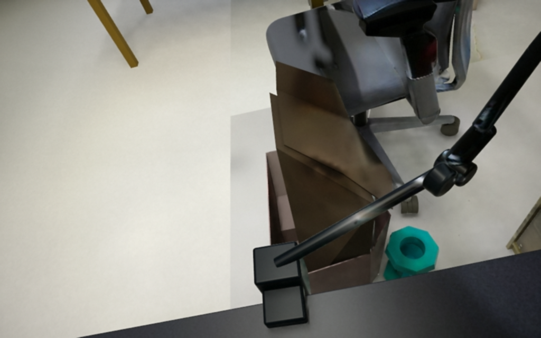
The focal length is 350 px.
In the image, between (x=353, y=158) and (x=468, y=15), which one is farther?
(x=468, y=15)

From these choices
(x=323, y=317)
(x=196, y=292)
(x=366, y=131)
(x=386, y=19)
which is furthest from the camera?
(x=366, y=131)

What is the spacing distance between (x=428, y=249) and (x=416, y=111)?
362 mm

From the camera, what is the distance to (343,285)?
1043 mm

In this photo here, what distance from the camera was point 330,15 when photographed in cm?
114.0

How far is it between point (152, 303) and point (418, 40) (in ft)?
3.756

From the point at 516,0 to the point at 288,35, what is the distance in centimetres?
142.3

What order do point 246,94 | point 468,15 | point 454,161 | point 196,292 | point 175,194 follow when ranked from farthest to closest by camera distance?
point 246,94
point 175,194
point 196,292
point 468,15
point 454,161

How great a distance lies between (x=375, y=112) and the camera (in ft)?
5.013

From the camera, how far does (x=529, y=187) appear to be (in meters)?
1.174

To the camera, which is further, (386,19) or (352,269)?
(352,269)

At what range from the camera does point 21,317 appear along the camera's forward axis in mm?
1307

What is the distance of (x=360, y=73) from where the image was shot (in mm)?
937

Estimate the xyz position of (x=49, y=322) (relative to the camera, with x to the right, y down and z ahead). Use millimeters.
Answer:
(-800, 559, 1268)

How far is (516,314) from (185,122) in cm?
161.9

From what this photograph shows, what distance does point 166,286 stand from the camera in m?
1.252

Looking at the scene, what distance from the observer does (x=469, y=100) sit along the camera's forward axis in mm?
1453

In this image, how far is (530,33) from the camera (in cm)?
160.9

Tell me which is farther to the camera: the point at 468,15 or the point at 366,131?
the point at 366,131

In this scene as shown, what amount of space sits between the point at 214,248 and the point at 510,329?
3.460 ft

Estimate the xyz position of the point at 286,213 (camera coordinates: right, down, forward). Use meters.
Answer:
(0.055, 0.154, 1.202)

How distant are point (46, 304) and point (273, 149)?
106.8cm

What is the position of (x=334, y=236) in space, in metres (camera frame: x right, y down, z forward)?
(0.072, 0.077, 0.398)
